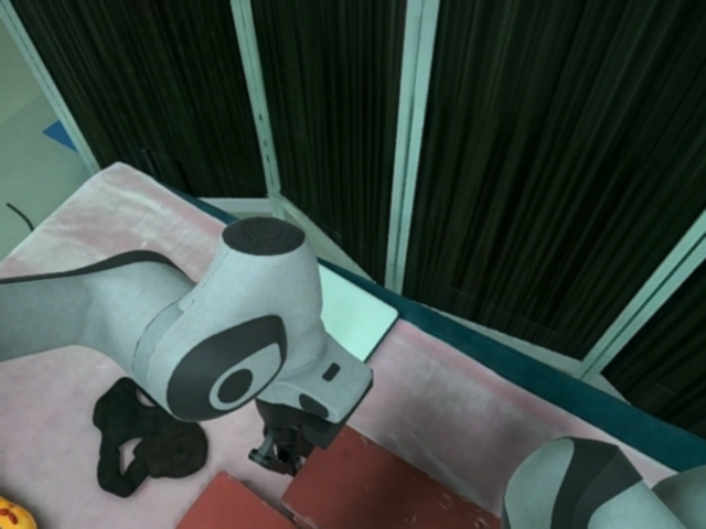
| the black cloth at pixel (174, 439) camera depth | 85.7 cm |
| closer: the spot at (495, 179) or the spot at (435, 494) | the spot at (435, 494) |
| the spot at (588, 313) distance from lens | 122.7 cm |
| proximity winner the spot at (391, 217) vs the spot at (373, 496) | the spot at (373, 496) |
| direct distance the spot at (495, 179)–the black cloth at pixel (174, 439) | 68.1 cm |
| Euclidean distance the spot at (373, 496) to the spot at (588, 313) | 77.4 cm |
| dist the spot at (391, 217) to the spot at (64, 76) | 85.8 cm |
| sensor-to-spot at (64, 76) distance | 136.5 cm |
